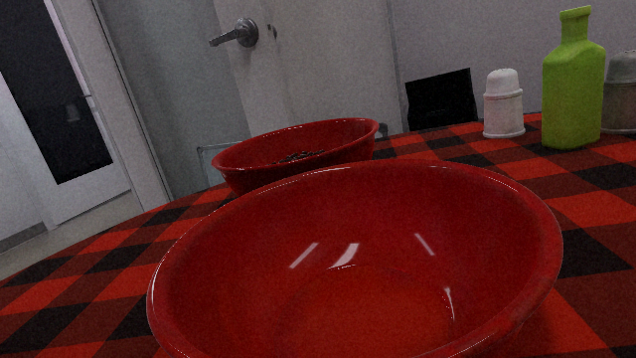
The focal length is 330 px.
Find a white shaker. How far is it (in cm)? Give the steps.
Pixel: (504, 114)
Endpoints: (504, 68), (504, 138)
Size in the image = 138 - 68 = 70 px
Actual size ≈ 7.4 cm
Distance from the camera = focal length * actual size / size in the image = 330 * 7.4 / 70 = 34.9 cm
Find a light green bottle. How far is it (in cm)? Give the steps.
Pixel: (580, 108)
Endpoints: (570, 150), (576, 8)
Size in the image = sqrt((576 - 570)^2 + (150 - 8)^2) = 142 px
Actual size ≈ 11.8 cm
Distance from the camera = focal length * actual size / size in the image = 330 * 11.8 / 142 = 27.4 cm
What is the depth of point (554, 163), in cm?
28.5
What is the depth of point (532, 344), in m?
0.133
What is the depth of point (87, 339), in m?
0.195
